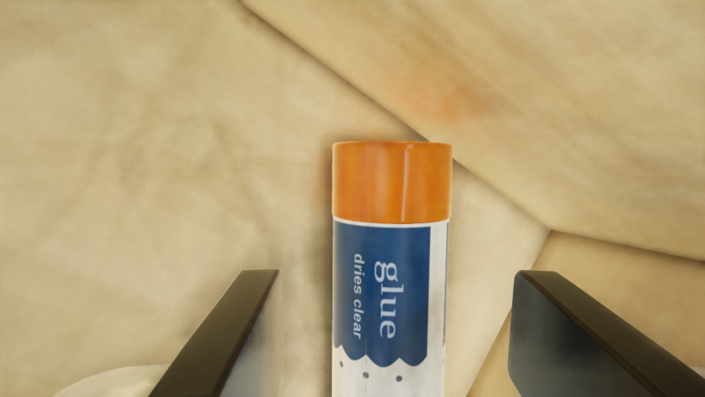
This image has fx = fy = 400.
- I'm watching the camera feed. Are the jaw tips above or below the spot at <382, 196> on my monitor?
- below
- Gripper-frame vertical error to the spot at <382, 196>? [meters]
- up 0.021 meters
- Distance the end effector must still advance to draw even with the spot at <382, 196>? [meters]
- 0.007 meters
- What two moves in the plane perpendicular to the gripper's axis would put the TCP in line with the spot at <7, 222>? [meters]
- left 0.077 meters / up 0.016 meters
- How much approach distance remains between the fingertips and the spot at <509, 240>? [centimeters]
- 4.7 centimeters
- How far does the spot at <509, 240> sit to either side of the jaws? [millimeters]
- right 40 millimeters
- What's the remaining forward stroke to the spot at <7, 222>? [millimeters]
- 6 millimeters
